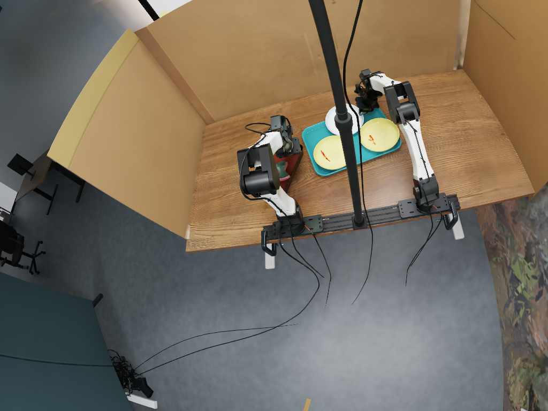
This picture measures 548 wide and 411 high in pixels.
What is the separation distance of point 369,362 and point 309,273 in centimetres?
70.2

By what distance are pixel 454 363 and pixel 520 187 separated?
1071mm

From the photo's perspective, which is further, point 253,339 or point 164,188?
point 253,339

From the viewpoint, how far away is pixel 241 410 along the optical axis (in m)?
1.411

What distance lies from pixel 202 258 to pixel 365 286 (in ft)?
4.127

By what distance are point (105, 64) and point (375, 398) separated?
7.195 feet

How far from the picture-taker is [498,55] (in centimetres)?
71.6

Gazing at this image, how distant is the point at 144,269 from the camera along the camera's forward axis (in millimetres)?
2209

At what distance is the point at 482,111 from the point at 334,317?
143.8 cm

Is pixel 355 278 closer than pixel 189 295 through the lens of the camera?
Yes

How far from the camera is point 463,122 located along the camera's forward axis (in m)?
0.969

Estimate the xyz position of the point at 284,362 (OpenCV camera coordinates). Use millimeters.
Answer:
(67, 1002, 1486)

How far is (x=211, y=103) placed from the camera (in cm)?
140.1

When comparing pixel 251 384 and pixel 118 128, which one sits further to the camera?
pixel 251 384

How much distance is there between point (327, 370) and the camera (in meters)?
1.377

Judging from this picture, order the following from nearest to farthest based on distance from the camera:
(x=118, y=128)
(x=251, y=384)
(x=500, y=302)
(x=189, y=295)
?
(x=118, y=128) < (x=500, y=302) < (x=251, y=384) < (x=189, y=295)

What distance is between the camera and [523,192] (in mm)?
745

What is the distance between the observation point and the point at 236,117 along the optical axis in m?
1.488

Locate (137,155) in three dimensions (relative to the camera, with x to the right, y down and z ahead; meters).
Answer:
(-0.570, -0.209, 0.991)

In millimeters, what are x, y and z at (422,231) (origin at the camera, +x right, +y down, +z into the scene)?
(967, 169, 1528)

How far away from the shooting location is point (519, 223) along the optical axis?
896mm

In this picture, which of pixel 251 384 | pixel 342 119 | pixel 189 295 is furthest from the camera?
pixel 189 295

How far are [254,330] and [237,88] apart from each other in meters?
1.514
